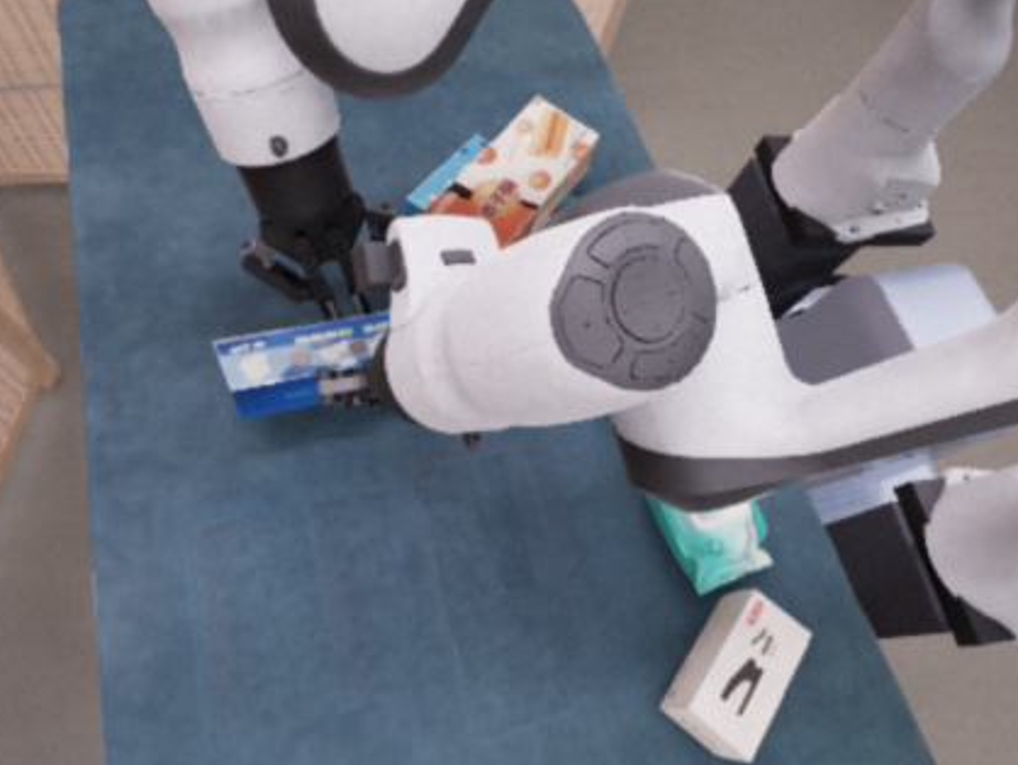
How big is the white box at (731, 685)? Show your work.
Actual size ~ 13.5 cm
Edges: (701, 741), (776, 605)
Apparent size = sqrt((776 - 701)**2 + (741 - 605)**2) = 155 px
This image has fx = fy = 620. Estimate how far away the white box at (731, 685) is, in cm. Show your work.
Distance = focal length * actual size / apparent size = 620 * 13.5 / 155 = 54.0 cm
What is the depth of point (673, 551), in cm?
61.1
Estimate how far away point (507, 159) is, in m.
0.66
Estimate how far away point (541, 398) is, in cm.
25.7
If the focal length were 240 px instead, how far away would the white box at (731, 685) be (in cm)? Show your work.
Distance = focal length * actual size / apparent size = 240 * 13.5 / 155 = 20.9 cm
